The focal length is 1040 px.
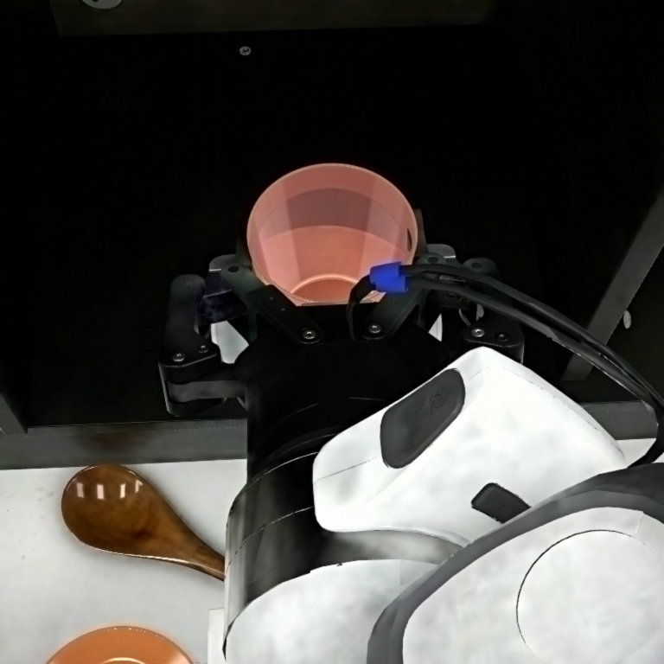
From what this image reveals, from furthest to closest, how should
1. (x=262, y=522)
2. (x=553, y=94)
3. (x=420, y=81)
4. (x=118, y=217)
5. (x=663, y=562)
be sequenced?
(x=420, y=81), (x=118, y=217), (x=553, y=94), (x=262, y=522), (x=663, y=562)

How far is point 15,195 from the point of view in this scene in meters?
0.540

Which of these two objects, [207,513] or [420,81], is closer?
[207,513]

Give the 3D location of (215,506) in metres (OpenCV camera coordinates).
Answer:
(-0.068, 0.102, 0.611)

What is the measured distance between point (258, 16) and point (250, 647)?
1.555 feet

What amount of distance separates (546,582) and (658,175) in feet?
0.751

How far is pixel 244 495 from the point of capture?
329 mm

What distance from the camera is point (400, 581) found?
11.10 inches

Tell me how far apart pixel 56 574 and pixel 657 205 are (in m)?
0.385

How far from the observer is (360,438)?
31.0cm

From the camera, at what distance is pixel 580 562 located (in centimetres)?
22.3

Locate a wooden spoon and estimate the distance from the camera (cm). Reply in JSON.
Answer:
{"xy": [119, 524], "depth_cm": 60.0}

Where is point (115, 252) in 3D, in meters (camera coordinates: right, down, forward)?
(-0.124, -0.046, 0.598)

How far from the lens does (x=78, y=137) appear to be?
63.5cm

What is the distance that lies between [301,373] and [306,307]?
68mm

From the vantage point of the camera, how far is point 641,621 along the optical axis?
20.7 cm

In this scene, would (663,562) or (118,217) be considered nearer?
(663,562)

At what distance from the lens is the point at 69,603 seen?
0.584 metres
